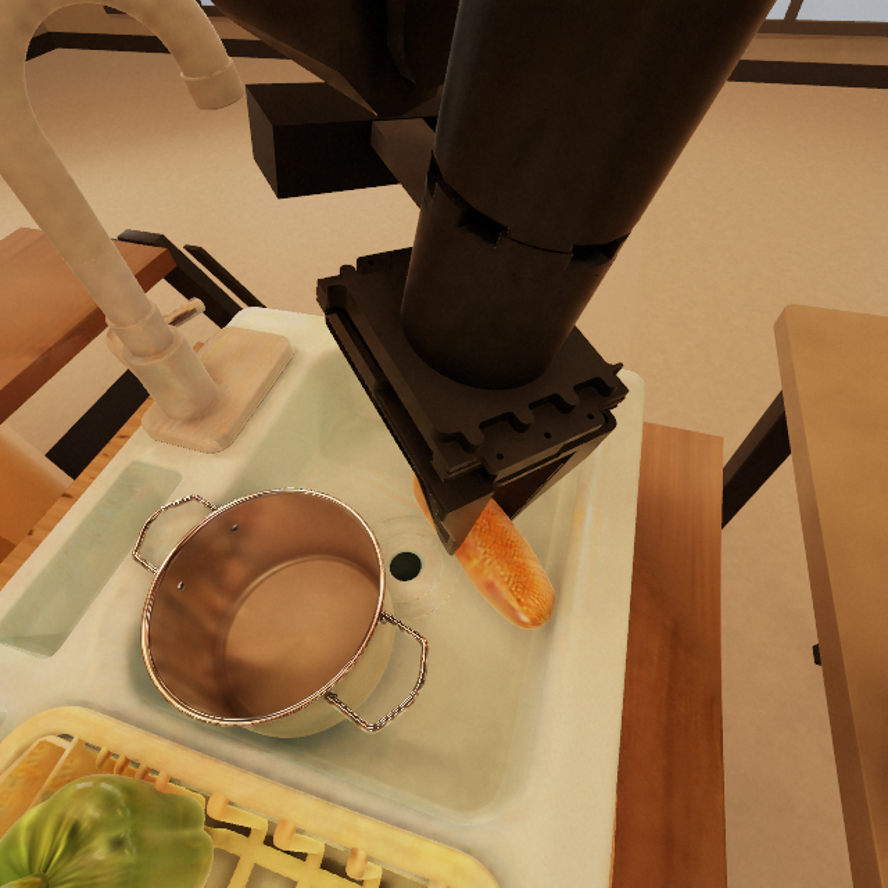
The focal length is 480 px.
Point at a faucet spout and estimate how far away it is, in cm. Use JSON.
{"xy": [131, 315], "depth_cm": 20.9}
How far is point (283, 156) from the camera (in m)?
0.162
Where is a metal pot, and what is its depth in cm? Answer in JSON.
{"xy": [269, 590], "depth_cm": 26.1}
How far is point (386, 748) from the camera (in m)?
0.219
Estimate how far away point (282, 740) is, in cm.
21.6
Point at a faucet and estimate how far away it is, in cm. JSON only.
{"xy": [249, 360], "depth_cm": 28.0}
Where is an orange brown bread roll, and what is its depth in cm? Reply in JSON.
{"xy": [483, 562], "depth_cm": 21.4}
